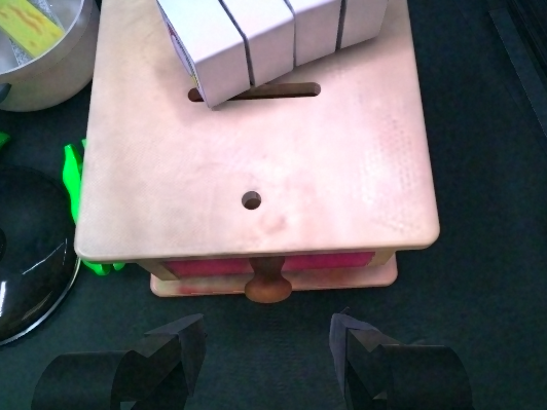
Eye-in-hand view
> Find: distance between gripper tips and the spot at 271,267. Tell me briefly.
Around 5.2 cm, I'd say.
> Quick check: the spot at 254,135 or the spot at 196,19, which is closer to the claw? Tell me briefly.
That's the spot at 254,135.
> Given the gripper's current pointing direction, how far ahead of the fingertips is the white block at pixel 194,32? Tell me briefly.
1.3 cm ahead.
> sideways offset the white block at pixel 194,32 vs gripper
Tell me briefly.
Looks like 2.8 cm left.
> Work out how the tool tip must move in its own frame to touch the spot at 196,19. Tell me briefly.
It's 2.8 cm left, 12.0 cm up and 1.6 cm forward.
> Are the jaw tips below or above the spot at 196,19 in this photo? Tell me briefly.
The jaw tips appear below the spot at 196,19 in the photo.
